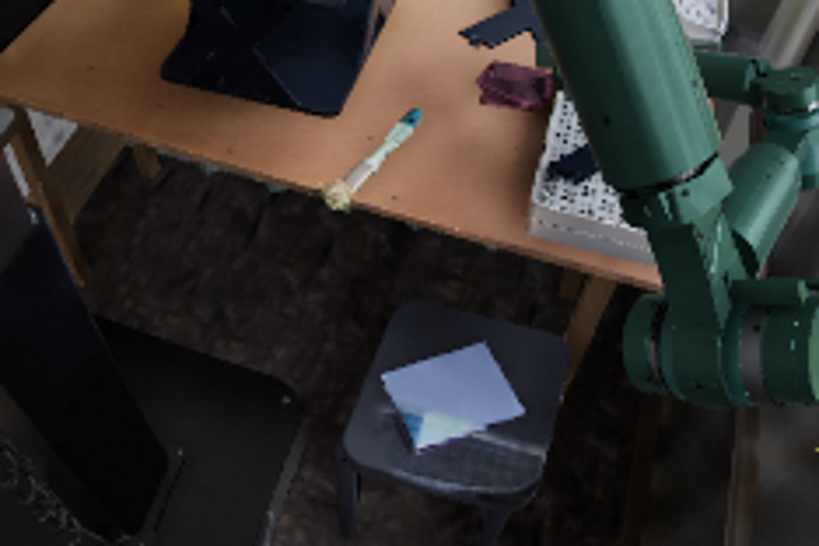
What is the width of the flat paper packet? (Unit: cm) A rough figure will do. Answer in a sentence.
The real width of the flat paper packet is about 16 centimeters.
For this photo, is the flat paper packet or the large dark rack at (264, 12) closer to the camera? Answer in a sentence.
In the depth comparison of the flat paper packet and the large dark rack at (264, 12), the closer one is the large dark rack.
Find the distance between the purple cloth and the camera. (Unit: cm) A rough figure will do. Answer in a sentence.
Measured from the camera, the purple cloth is 103 centimeters away.
